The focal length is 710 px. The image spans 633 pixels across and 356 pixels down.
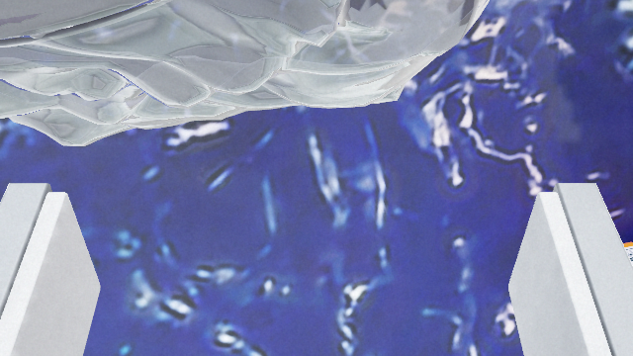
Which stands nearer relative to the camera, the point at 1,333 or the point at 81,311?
the point at 1,333

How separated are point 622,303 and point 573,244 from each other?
12 mm

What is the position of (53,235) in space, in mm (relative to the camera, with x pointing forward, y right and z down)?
(111, -41, 9)

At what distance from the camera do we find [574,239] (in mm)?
109

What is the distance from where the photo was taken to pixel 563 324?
4.14 inches

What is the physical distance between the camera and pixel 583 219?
4.38 inches

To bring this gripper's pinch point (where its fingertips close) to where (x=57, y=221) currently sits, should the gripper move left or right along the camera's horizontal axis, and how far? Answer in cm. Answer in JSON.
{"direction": "left", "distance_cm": 3.9}

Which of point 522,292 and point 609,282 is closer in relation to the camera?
point 609,282

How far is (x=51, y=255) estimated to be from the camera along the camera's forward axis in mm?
110

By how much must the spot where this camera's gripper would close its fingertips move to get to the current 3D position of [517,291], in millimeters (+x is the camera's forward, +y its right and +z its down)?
(2, 39, 9)

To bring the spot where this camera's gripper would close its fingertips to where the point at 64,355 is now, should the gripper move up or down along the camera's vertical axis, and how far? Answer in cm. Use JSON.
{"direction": "down", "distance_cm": 1.8}

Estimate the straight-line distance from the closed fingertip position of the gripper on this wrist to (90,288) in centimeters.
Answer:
4.0

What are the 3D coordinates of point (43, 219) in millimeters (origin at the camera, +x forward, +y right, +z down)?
(112, -43, 7)

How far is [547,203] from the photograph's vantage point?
0.12 meters

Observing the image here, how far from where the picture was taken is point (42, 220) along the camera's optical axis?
0.11 meters

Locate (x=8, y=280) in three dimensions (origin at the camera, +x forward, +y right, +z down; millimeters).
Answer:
(103, -45, 15)

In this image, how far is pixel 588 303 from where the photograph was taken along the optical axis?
0.332 ft

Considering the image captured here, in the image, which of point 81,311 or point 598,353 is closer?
point 598,353

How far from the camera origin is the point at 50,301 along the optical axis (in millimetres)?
110

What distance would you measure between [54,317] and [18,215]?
1.7cm

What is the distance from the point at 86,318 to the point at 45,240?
0.078ft

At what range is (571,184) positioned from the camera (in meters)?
0.12

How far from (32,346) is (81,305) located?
22mm
